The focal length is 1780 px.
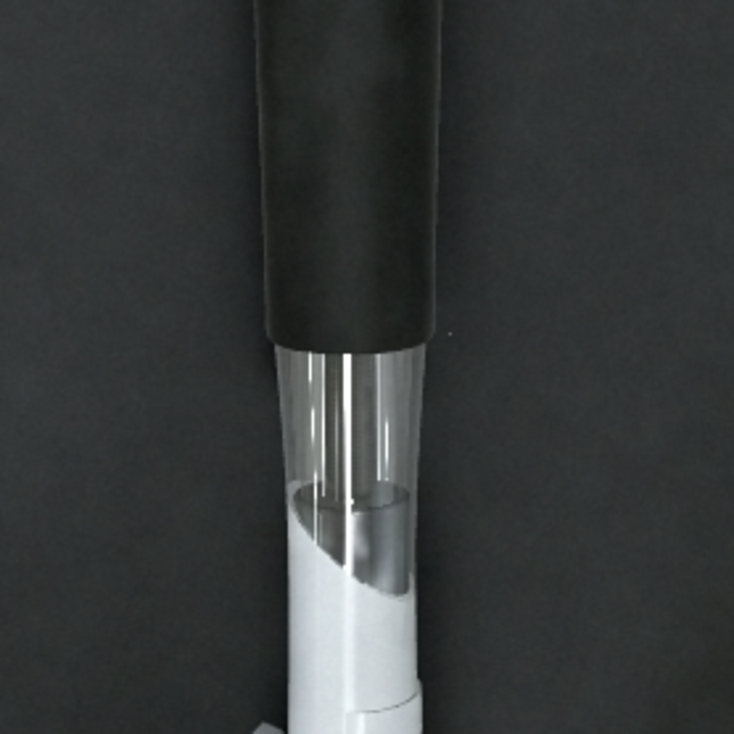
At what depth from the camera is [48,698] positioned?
0.128 metres

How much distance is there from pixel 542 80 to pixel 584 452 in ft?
0.085

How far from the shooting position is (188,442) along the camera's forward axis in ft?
0.407

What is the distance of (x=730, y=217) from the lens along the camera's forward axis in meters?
0.122

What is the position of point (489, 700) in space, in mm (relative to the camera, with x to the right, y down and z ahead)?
(9, 24, 129)

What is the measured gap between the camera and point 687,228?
122mm

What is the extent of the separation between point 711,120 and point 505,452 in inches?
1.05

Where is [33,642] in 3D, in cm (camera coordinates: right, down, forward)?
(-2.4, 2.0, 12.7)

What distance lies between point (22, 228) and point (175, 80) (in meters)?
0.014

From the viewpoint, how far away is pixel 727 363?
0.406ft

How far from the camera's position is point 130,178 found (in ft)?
0.393

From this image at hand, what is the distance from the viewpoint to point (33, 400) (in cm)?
12.3

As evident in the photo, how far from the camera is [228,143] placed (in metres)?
0.120

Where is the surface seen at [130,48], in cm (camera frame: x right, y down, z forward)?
(-1.6, -2.1, 11.8)

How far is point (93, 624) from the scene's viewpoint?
0.127 metres
